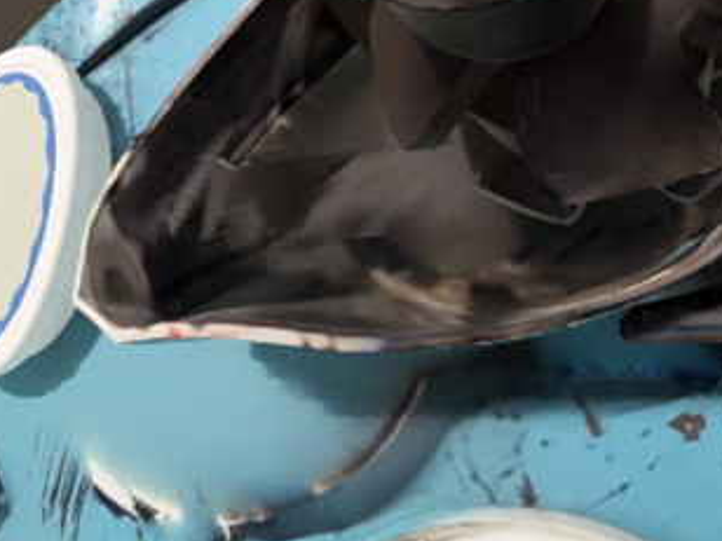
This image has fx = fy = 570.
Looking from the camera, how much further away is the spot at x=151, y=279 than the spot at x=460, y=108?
3 inches
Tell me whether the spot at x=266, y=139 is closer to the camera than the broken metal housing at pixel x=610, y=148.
nope
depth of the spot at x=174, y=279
6 inches
